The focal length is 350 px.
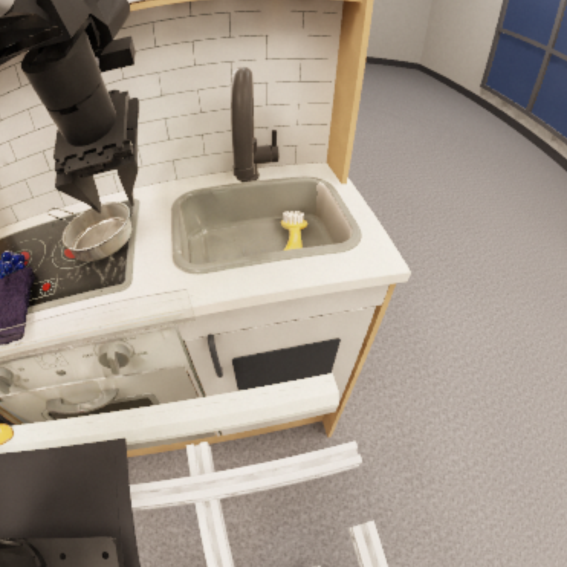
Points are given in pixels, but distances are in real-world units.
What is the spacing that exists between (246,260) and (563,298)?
5.288 feet

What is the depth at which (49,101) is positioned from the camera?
0.725ft

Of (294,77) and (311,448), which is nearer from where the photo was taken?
(294,77)

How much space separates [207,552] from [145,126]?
1.749 ft

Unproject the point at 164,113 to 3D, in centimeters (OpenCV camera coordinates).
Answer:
(-17.2, -25.4, 46.1)

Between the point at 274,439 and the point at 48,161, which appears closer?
the point at 48,161

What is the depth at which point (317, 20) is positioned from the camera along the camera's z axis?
15.91 inches

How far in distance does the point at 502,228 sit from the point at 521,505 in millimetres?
1369

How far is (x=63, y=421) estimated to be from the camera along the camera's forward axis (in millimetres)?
270

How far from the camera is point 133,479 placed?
78.1 cm

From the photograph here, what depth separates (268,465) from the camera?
254 mm

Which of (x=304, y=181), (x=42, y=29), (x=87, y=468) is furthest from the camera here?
(x=304, y=181)

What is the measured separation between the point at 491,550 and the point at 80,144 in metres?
1.190

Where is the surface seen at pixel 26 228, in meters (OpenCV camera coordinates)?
(-0.420, -0.108, 0.473)

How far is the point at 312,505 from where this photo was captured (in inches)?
29.79

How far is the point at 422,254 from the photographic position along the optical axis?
4.617ft

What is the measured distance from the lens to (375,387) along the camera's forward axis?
991mm
